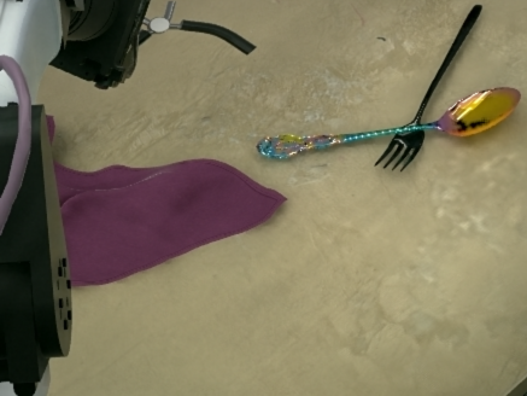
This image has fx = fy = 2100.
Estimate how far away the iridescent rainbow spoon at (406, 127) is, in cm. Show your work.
Real span ≈ 19.4 cm
Endpoints: (266, 157), (517, 104)
Span in the image = √((517 − 266)² + (157 − 104)²) = 257 px
Depth = focal length × real span / span in the image = 2100 × 19.4 / 257 = 158.5 cm
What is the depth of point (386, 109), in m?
1.621
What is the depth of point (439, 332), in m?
1.469
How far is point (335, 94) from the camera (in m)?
1.635
